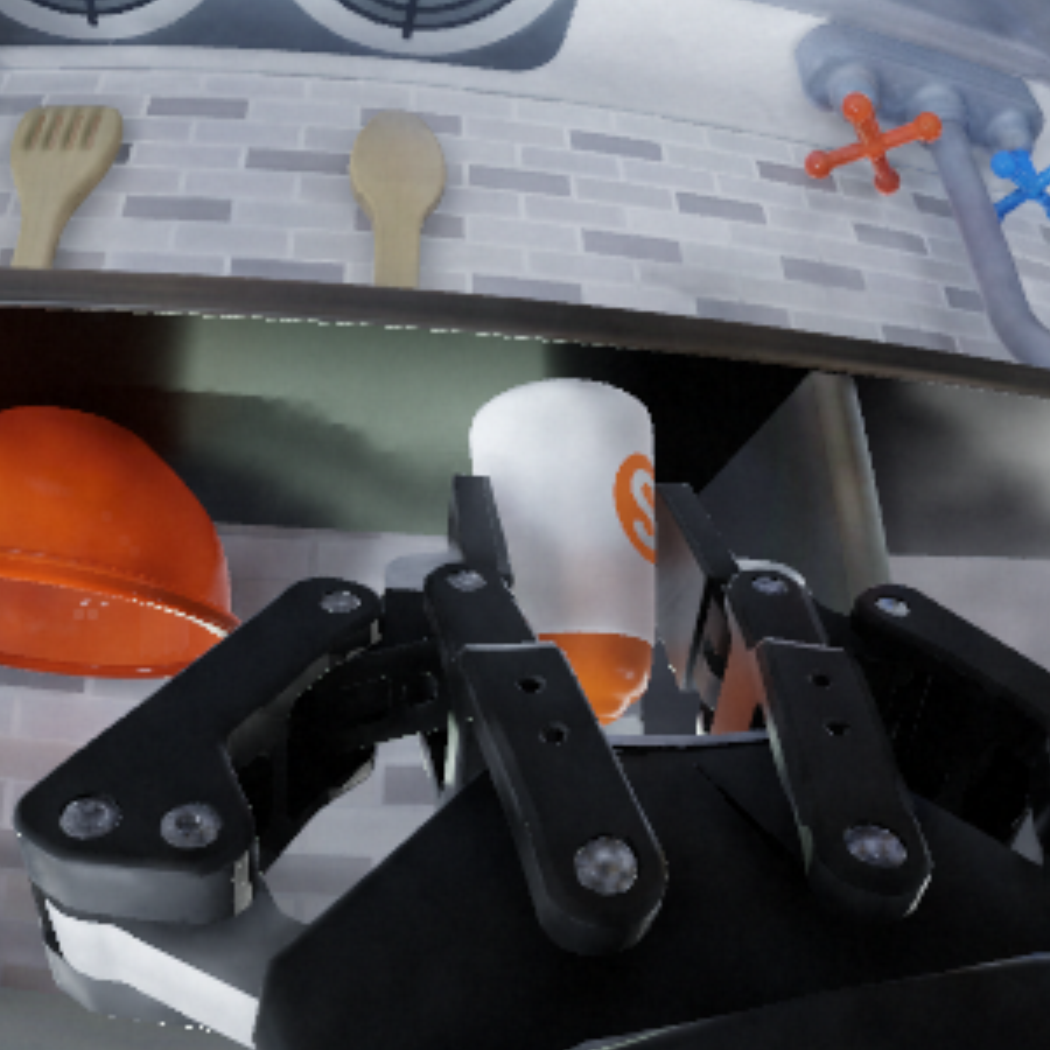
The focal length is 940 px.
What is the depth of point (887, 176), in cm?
33.9
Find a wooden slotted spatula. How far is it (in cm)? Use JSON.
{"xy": [54, 183], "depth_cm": 33.6}
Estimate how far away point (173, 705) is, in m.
0.10
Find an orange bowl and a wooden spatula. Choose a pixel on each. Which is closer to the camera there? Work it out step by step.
Orange bowl: pixel (99, 558), depth ≈ 19.0 cm
Wooden spatula: pixel (379, 169), depth ≈ 35.4 cm
Comparison: 19.0 < 35.4
Answer: orange bowl
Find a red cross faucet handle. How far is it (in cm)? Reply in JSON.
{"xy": [820, 159], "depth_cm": 33.7}
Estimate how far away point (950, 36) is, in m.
0.33
